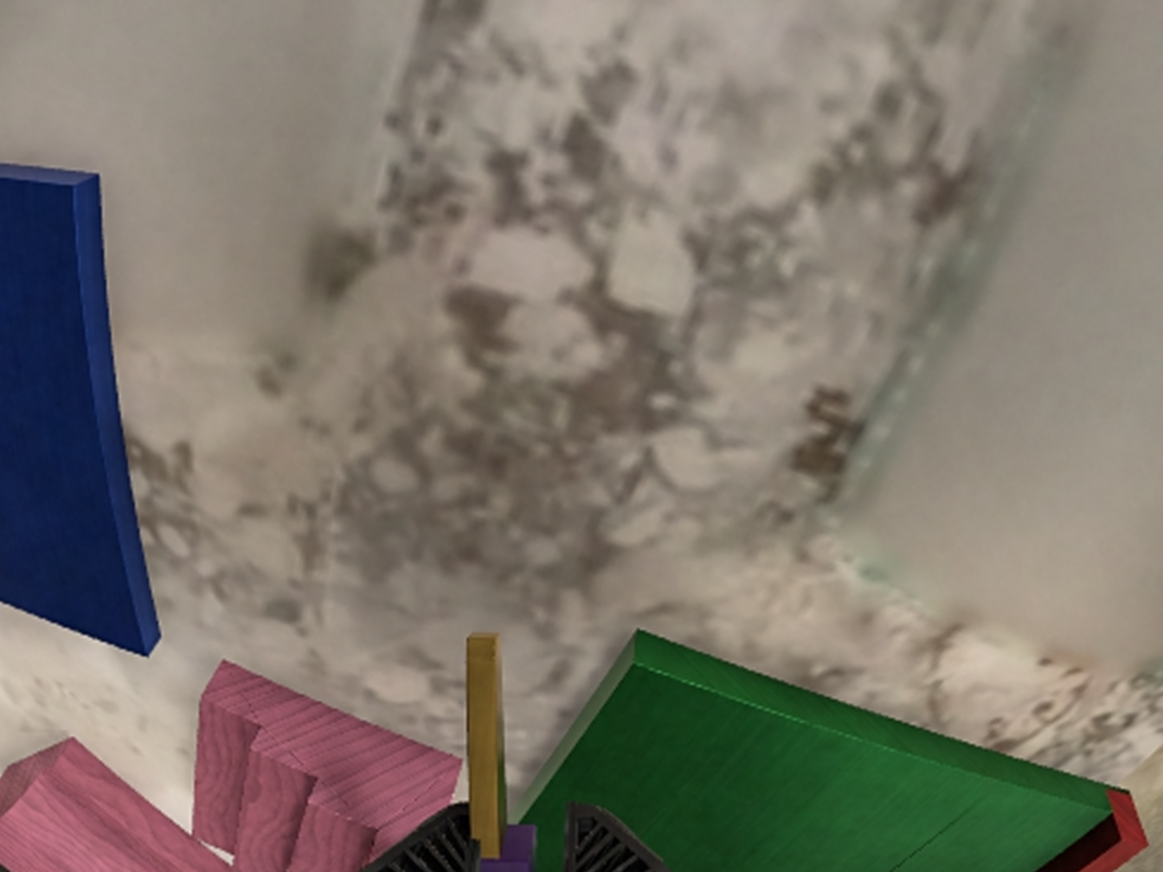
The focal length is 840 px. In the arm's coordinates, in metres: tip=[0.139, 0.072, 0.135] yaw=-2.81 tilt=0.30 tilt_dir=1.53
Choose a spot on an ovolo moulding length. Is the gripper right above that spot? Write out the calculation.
Ovolo moulding length: at (152, 870)
Spot straight below the gripper: (551, 614)
Gap right in the picture ≈ -0.159 m
Gap up in the picture ≈ -0.146 m
Picture right, in the arm's axes = (cos(yaw), sin(yaw)) = (cos(-2.81), sin(-2.81)) = (-0.946, -0.326)
Picture up, in the arm's axes = (-sin(yaw), cos(yaw)) = (0.326, -0.946)
Move = gap right · picture right + gap up · picture up = -0.159 · (-0.946, -0.326) + (-0.146) · (0.326, -0.946) = (0.103, 0.190) m
Goal = tip + move = (0.139, 0.072) + (0.103, 0.190) = (0.242, 0.262) m
Distance to move = √(0.103² + 0.190²) = 0.216 m
Lined up (within 0.02 m)? 0.216 ≥ 0.02, so no
